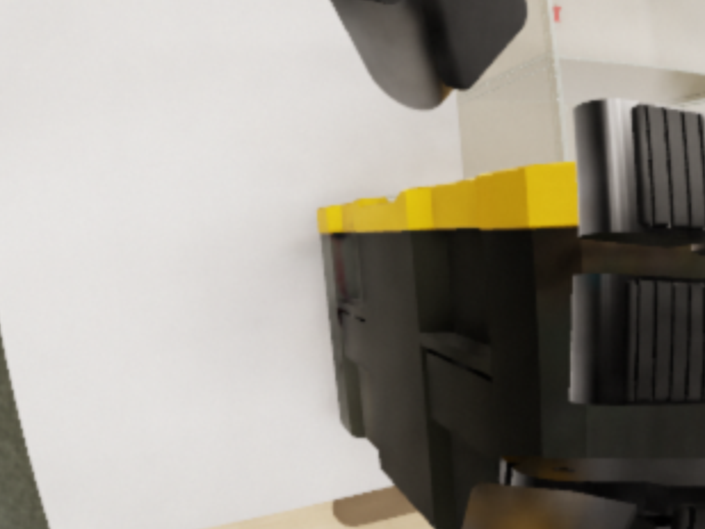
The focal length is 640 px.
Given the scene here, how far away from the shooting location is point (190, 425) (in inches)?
17.58

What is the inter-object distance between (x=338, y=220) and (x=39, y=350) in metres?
0.23

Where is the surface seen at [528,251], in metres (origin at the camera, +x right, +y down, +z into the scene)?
(0.049, -0.004, 0.176)

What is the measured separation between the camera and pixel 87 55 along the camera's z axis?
0.42 m

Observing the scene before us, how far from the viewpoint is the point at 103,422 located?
43.0 cm

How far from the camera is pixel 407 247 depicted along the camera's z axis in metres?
0.27

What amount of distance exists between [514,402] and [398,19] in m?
0.14

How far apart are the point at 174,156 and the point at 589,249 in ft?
1.11

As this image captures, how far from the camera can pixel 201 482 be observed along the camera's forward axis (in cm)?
45.0

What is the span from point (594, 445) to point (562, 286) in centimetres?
4.7

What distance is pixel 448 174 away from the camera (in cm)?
48.9

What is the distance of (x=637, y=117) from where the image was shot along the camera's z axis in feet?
0.32

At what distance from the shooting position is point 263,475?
0.46 m

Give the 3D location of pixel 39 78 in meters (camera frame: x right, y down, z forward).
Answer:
(-0.220, -0.136, 0.410)

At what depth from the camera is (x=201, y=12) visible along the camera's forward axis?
43.7 centimetres

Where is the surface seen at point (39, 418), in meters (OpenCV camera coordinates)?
(-0.226, 0.105, 0.417)

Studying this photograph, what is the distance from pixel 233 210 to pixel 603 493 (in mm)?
406

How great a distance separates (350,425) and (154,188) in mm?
213
